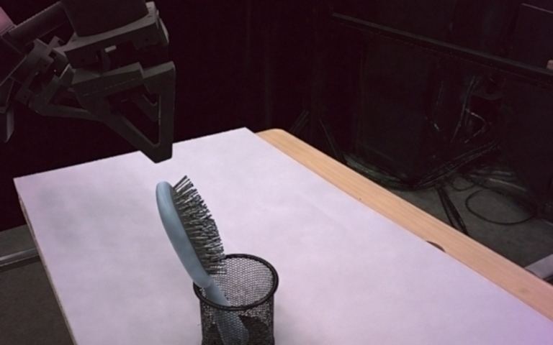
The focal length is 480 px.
> Compute the norm of the vector from the black mesh cup at [196, 289] to the light blue hairbrush at [172, 208]. (Unit: centimeters) No need to be exact.
11 cm.
> Estimate the camera's range to the light blue hairbrush at [172, 208]. (Unit: centimeters) No need to be exact.
43 cm.
> Depth to the spot at [75, 112], please. (Unit: centimeters) No need to be exact.
59 cm.
